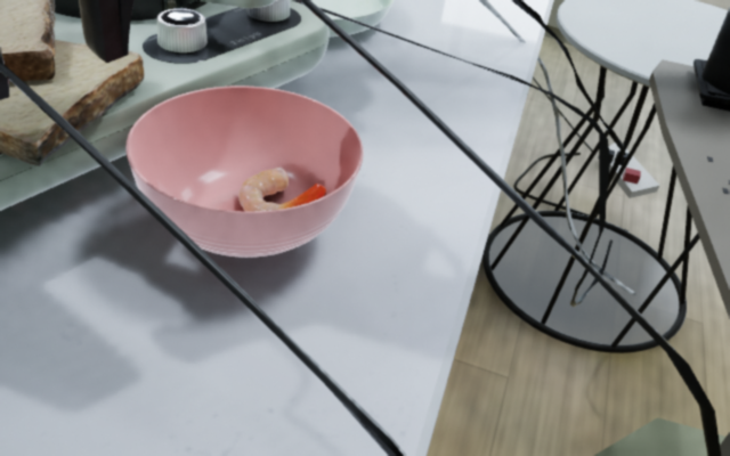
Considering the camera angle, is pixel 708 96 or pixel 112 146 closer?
pixel 112 146

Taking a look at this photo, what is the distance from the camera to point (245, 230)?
1.173ft

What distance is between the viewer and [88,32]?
351 mm

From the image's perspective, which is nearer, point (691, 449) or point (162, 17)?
point (162, 17)

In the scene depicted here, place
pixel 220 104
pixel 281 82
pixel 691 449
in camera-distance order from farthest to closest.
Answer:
pixel 691 449 → pixel 281 82 → pixel 220 104

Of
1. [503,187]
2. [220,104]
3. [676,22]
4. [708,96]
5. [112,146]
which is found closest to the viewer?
[503,187]

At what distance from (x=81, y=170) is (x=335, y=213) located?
0.155 m

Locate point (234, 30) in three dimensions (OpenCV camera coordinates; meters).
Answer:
(-0.095, -0.144, 0.512)

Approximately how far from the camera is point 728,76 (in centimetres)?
62.6

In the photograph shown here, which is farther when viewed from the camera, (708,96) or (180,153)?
(708,96)

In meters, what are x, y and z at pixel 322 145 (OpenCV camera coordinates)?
(-0.027, -0.052, 0.447)

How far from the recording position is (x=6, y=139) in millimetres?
355

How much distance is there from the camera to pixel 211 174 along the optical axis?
1.474 feet

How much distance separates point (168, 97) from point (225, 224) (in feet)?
0.414

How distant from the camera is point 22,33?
1.308 feet

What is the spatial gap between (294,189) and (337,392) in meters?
0.256

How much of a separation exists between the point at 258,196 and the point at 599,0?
1.157 m

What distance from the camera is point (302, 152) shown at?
456mm

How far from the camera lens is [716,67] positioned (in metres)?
0.635

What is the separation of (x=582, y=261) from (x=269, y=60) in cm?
31.0

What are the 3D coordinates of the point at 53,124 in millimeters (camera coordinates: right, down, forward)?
(-159, -52, 359)

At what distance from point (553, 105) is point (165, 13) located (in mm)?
457

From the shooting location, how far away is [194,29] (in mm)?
465
